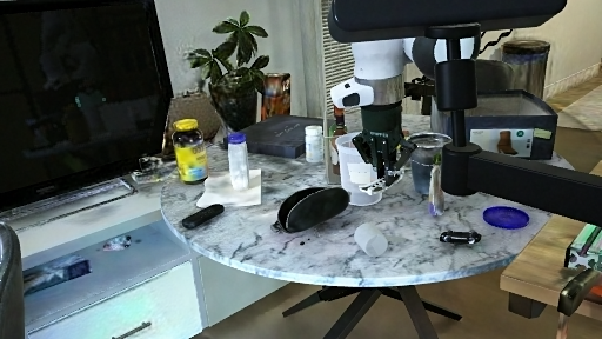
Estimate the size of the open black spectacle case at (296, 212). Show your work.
Actual size ≈ 17.0 cm
Opposite edges: (270, 226), (345, 189)
Apparent size = √((345 - 270)² + (226 - 189)²) = 84 px
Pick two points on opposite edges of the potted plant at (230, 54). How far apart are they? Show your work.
Actual size ≈ 33.8 cm
Opposite edges: (216, 24), (257, 109)
Apparent size = √((257 - 216)² + (109 - 24)²) = 94 px
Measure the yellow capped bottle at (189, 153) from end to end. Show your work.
Actual size ≈ 14.2 cm
Opposite edges: (186, 130), (195, 184)
Apparent size = √((195 - 186)² + (184 - 130)²) = 55 px
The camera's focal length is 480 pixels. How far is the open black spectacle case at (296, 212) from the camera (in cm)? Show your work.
Depth = focal length × actual size / apparent size = 480 × 17.0 / 84 = 97.1 cm
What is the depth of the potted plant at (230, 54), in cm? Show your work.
Depth = focal length × actual size / apparent size = 480 × 33.8 / 94 = 172.6 cm
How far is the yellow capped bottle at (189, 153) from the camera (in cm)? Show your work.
Depth = focal length × actual size / apparent size = 480 × 14.2 / 55 = 123.9 cm
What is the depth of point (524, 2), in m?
0.346
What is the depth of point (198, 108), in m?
1.707
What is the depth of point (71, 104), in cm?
150.3
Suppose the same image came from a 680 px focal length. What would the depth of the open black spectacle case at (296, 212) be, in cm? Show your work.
Depth = focal length × actual size / apparent size = 680 × 17.0 / 84 = 137.6 cm
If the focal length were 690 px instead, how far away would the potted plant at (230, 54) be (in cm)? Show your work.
Depth = focal length × actual size / apparent size = 690 × 33.8 / 94 = 248.1 cm
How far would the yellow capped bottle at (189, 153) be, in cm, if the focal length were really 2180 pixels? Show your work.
Depth = focal length × actual size / apparent size = 2180 × 14.2 / 55 = 562.8 cm
